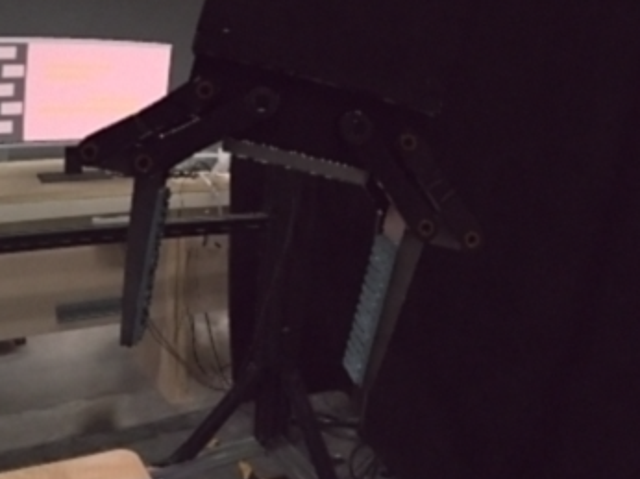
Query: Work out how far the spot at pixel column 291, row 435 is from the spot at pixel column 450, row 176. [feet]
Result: around 3.1 feet
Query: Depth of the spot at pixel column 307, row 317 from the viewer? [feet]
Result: around 5.3 feet
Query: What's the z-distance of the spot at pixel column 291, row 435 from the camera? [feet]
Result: around 5.3 feet
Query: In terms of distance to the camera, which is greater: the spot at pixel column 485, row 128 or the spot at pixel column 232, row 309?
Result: the spot at pixel column 232, row 309
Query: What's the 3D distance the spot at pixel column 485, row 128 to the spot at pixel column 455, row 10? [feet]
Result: around 3.2 feet
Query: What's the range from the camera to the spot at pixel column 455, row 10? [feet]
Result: around 0.6 feet
